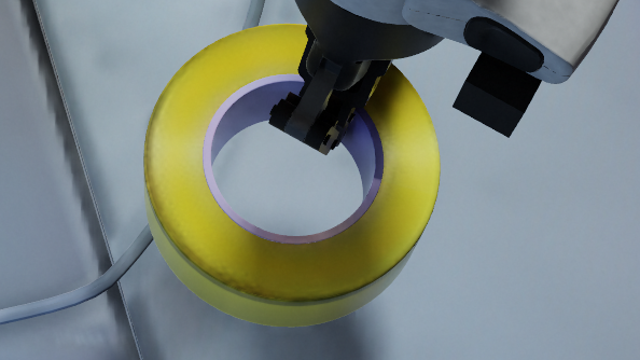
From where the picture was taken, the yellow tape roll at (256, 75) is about 71.1 cm away.
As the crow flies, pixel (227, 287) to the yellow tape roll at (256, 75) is 10.2 cm.
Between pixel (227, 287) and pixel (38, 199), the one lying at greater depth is pixel (38, 199).
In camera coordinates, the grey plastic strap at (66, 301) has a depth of 78.5 cm.
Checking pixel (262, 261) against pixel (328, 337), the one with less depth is pixel (262, 261).
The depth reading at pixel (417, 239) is 69.2 cm.
